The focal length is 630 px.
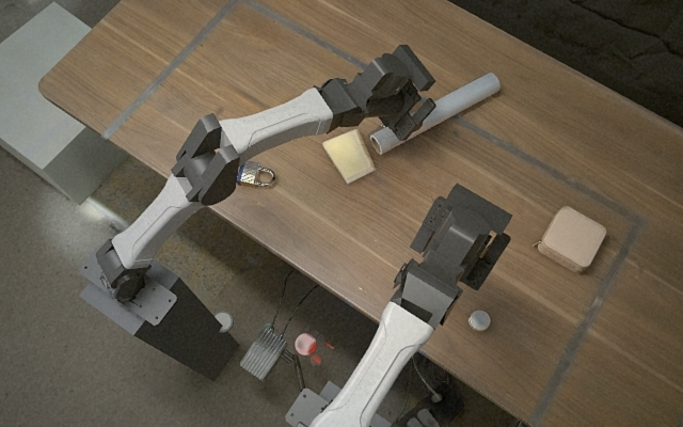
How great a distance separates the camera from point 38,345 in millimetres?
2060

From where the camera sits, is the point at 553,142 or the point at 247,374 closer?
the point at 553,142

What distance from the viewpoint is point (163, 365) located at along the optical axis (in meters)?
2.04

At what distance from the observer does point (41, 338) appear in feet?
6.78

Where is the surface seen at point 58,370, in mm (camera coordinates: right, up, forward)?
(-916, -509, 2032)

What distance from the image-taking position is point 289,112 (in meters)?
1.01

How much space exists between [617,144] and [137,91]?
3.486 feet

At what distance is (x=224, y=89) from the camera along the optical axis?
140.5cm

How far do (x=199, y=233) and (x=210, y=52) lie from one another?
90.3 cm

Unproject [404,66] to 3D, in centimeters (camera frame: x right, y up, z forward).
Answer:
(11.0, 25.4, 109.0)

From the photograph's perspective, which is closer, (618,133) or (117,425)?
(618,133)

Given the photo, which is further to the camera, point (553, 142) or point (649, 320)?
point (553, 142)

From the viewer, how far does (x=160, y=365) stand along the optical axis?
204.1 cm

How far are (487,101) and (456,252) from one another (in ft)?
2.26

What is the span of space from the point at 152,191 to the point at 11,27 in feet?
3.11

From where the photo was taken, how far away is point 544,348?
121.0cm

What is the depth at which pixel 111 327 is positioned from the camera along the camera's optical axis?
2084 millimetres
